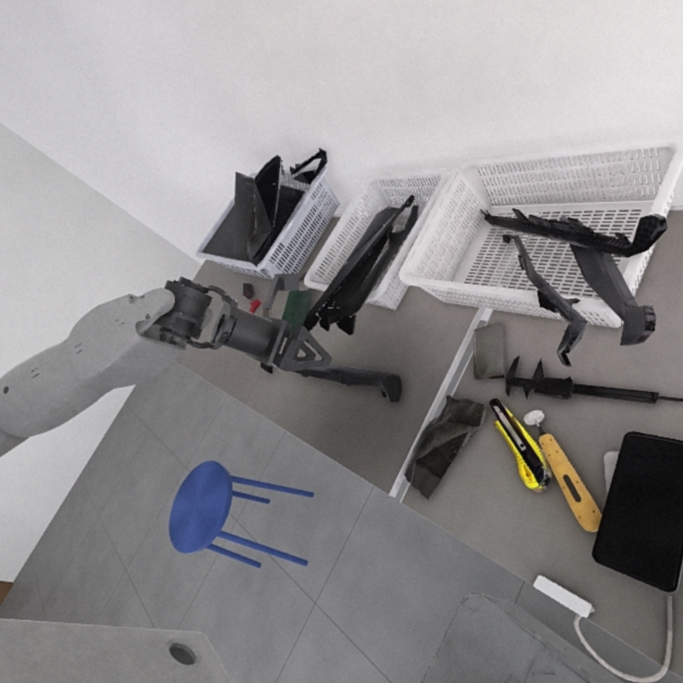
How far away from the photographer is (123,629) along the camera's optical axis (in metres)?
0.370

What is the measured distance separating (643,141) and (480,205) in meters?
0.310

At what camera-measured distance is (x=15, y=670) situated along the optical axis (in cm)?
28.3

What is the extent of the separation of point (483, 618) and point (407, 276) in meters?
0.806

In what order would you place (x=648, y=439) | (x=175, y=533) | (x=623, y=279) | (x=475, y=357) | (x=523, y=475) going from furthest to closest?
(x=175, y=533) > (x=475, y=357) > (x=523, y=475) > (x=623, y=279) > (x=648, y=439)

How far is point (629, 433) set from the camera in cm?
56.8

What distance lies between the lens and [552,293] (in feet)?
2.037

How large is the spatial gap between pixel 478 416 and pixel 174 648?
523 millimetres

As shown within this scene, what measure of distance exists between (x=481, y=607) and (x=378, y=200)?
101.1 centimetres

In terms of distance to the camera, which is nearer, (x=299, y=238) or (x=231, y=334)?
(x=231, y=334)

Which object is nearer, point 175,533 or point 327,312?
point 327,312

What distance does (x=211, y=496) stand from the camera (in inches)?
60.90

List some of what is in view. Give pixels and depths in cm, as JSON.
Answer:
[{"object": "white basket", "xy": [538, 171], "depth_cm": 82.4}, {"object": "black tablet", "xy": [652, 502], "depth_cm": 52.3}, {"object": "dark grey bar", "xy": [635, 318], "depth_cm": 52.7}, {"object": "black trim bar", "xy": [644, 239], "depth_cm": 58.6}]

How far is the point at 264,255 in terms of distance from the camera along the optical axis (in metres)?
1.226

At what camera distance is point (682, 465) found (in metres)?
0.521

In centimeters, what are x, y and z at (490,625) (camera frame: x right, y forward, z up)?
(33.5, 103.2, -64.1)

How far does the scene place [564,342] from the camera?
55.3 centimetres

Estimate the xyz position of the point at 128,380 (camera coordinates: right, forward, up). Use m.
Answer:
(-0.296, 0.633, -0.054)
